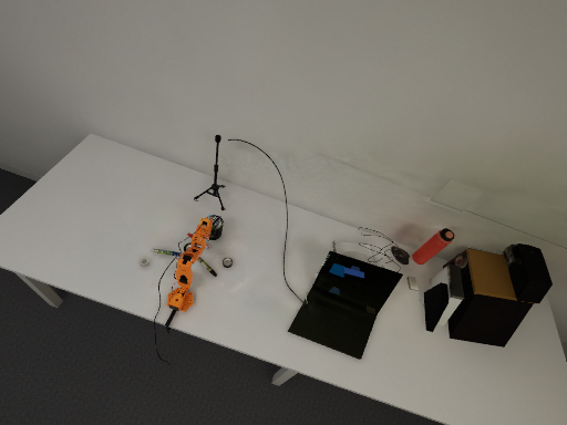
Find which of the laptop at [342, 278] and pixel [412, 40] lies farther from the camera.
the laptop at [342, 278]
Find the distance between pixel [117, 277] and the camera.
4.4 feet
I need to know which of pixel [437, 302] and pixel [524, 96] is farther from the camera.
pixel [437, 302]
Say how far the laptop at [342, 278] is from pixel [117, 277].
3.3 feet
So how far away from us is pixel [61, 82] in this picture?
5.1 feet
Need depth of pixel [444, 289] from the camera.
4.9 feet
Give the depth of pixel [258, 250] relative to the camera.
5.1 feet
